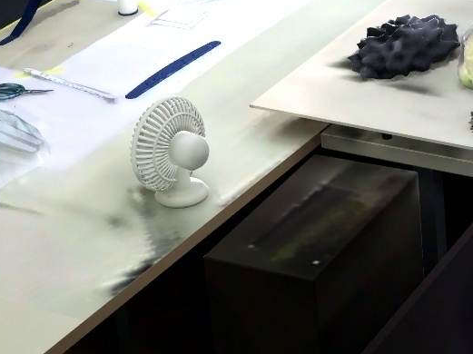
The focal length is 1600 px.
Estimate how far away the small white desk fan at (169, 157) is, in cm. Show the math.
True size: about 24.4 cm
Edges: (169, 96), (169, 207)
Size in the image = 207 - 96 = 111 px
Distance = focal length * true size / size in the image = 1600 * 24.4 / 111 = 351.7 cm
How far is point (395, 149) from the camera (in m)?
3.641
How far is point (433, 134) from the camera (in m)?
3.484
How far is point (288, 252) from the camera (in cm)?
333.0
